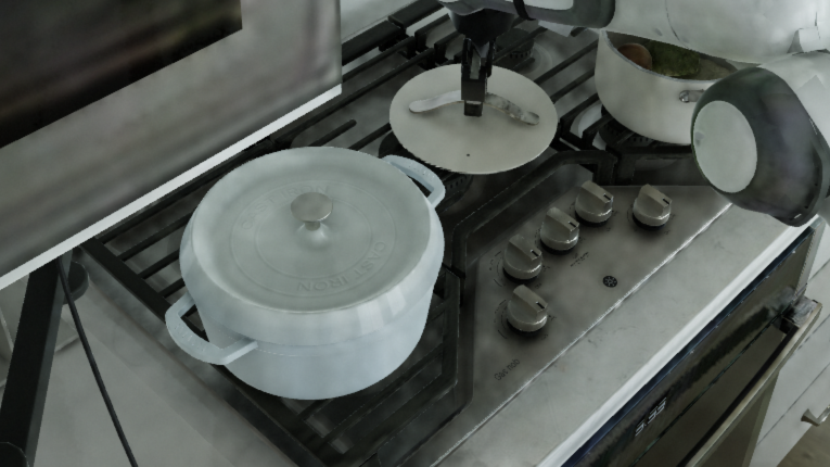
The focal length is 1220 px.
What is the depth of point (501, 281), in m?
1.311
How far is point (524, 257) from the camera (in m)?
1.297
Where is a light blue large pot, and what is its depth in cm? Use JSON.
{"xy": [237, 354], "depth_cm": 104.8}
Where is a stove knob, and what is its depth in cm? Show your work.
Pixel: (527, 307)
Edges: (510, 300), (545, 323)
Apparent span = √((545 - 510)² + (323 - 300)²) = 42 px
Real span ≈ 4.3 cm
Depth = focal length × real span / apparent span = 1220 × 4.3 / 42 = 124.9 cm
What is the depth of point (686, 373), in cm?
141.0
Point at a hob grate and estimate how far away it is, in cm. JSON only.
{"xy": [371, 445], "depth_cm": 110.2}
